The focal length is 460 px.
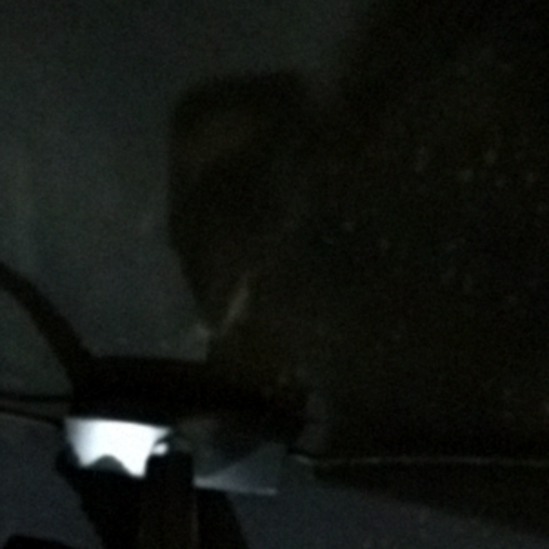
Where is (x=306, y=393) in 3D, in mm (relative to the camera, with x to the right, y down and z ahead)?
(7, 32, 120)

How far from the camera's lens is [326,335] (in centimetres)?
11.7

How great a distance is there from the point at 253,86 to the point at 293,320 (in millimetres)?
52

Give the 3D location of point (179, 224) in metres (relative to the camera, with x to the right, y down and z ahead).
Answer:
(-0.024, -0.011, 0.110)

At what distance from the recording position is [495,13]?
103mm

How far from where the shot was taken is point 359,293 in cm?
11.5

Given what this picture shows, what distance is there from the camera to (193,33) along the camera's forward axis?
9.6cm

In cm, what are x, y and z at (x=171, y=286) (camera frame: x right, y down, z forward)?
(-2.7, 0.4, 11.4)

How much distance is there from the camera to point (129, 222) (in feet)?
0.356

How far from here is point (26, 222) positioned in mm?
105

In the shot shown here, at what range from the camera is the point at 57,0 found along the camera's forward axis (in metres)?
0.090

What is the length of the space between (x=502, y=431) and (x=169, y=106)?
0.109 metres

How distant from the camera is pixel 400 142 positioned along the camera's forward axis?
10.8cm

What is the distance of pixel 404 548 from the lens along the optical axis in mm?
130
